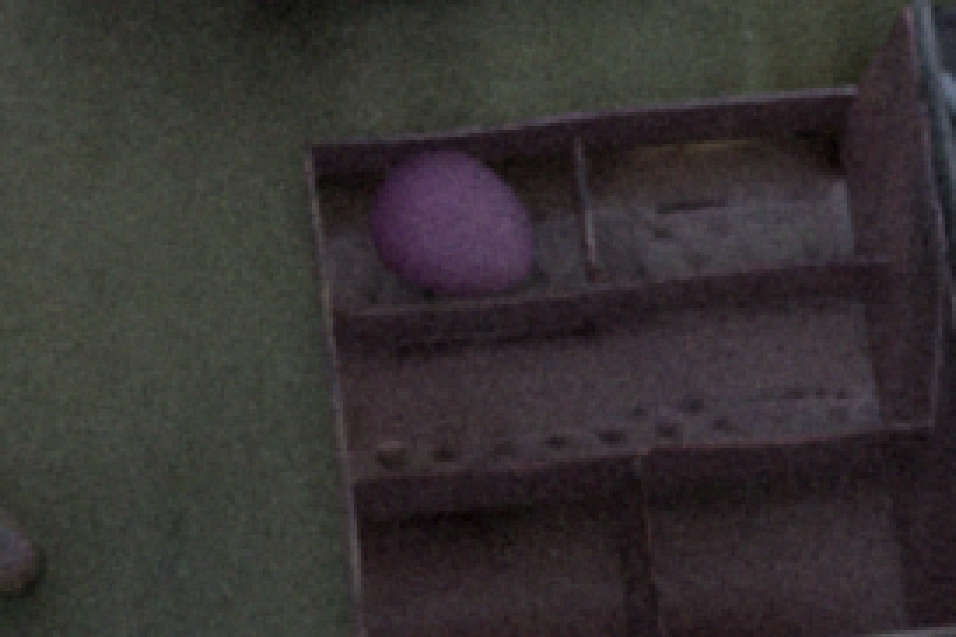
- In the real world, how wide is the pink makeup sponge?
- ~46 mm.
